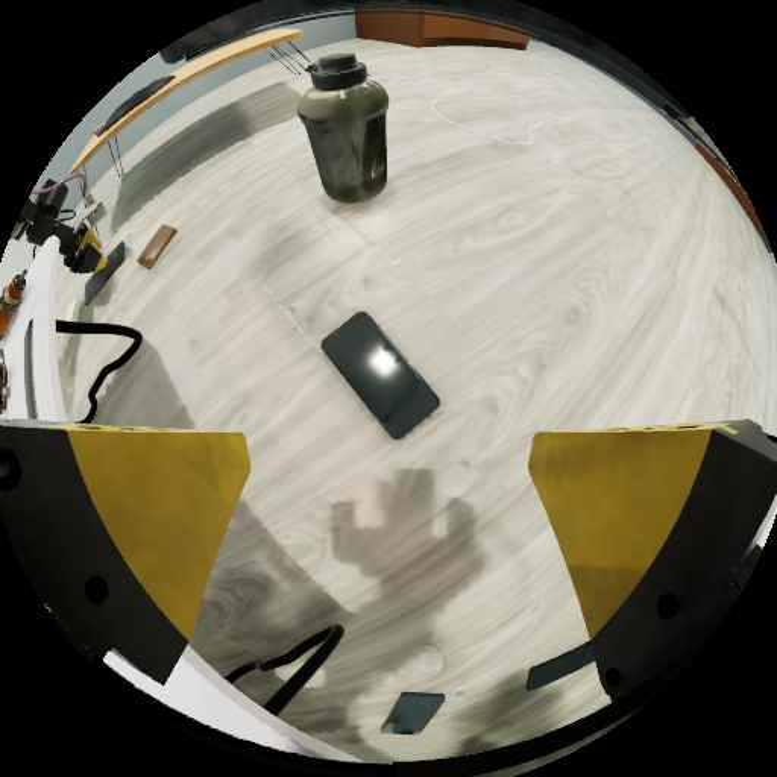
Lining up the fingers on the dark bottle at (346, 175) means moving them 2.2 in left and 9.7 in up.
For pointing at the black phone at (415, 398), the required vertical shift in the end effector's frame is down.
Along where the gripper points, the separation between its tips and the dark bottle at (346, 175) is 11.3 in.
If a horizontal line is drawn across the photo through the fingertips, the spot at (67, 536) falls below it.
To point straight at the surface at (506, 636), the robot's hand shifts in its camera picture down.
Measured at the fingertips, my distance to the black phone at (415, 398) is 9.1 in.
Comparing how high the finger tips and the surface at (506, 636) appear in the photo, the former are higher.
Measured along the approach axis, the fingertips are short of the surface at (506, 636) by 3.8 in.
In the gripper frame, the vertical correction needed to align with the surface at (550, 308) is 2.6 in up.
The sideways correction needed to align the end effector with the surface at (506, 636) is 6.7 in right.
